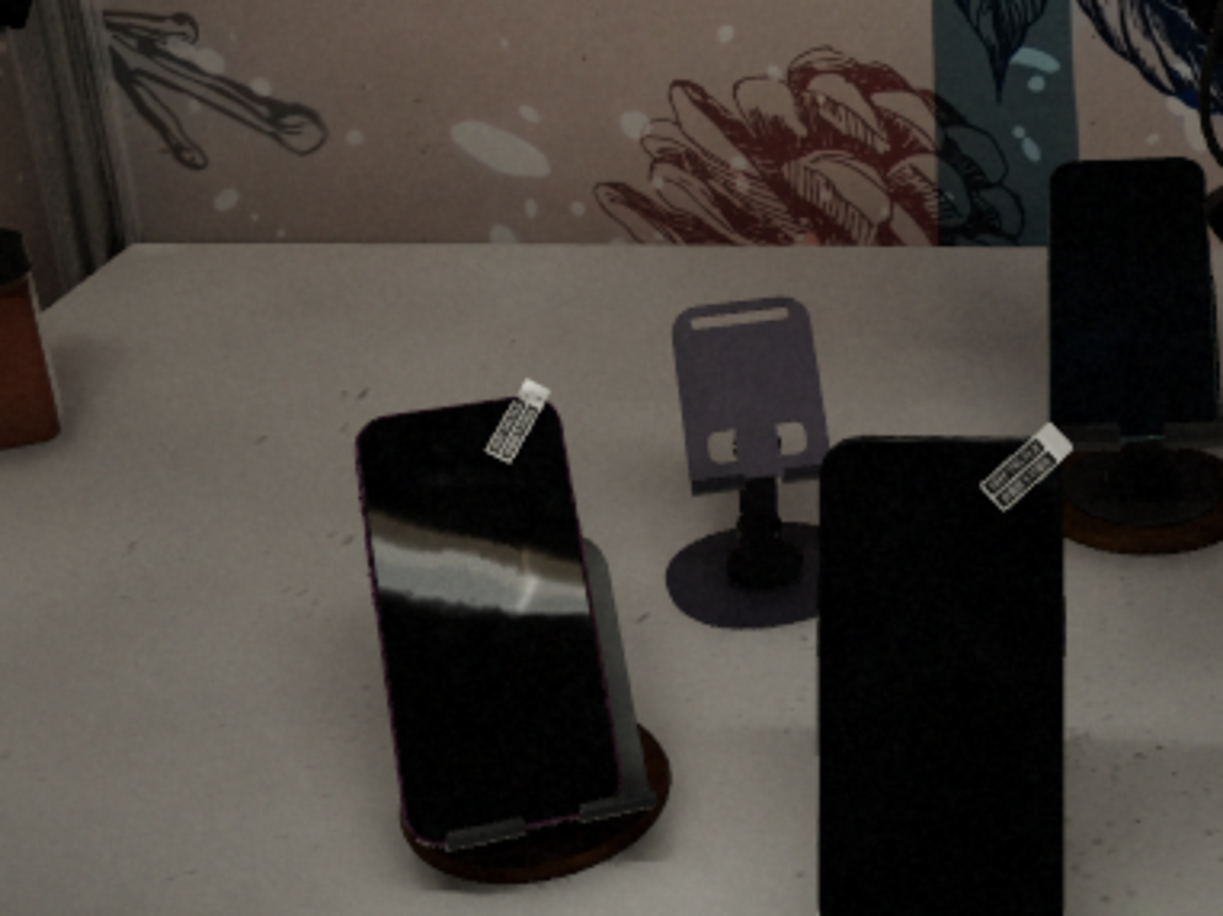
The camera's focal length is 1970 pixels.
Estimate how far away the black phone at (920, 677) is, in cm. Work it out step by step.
Physical span ≈ 7.1 cm
Edge pixels: (819, 677), (1066, 677)
Span in pixels = 1066 − 819 = 247 px
Depth = focal length × physical span ÷ span in pixels = 1970 × 7.1 ÷ 247 = 56.6 cm
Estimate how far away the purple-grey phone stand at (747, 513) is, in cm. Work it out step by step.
Physical span ≈ 13.7 cm
Edge pixels: (744, 630), (753, 298)
Span in pixels = √((753 − 744)² + (630 − 298)²) = 332 px
Depth = focal length × physical span ÷ span in pixels = 1970 × 13.7 ÷ 332 = 81.3 cm
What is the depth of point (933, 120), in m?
1.21
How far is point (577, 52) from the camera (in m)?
1.22
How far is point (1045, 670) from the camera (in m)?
0.57
